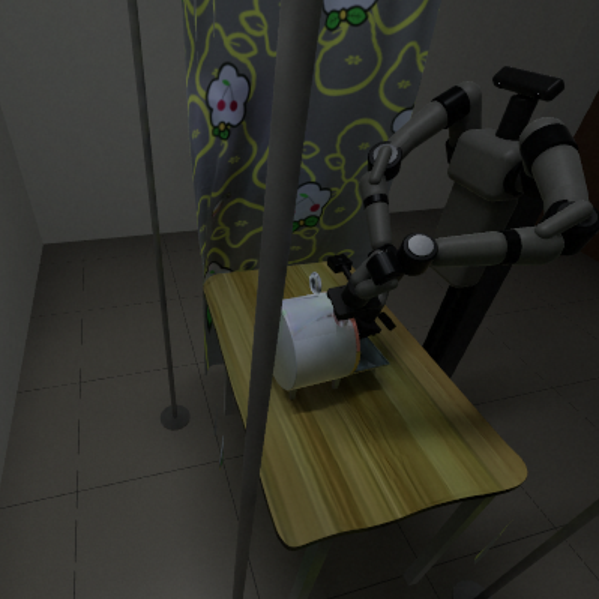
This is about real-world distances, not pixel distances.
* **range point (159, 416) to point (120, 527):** 1.7 feet.
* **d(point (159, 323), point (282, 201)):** 7.3 feet.
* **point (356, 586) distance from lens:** 4.6 feet.
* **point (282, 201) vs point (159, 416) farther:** Point (159, 416).
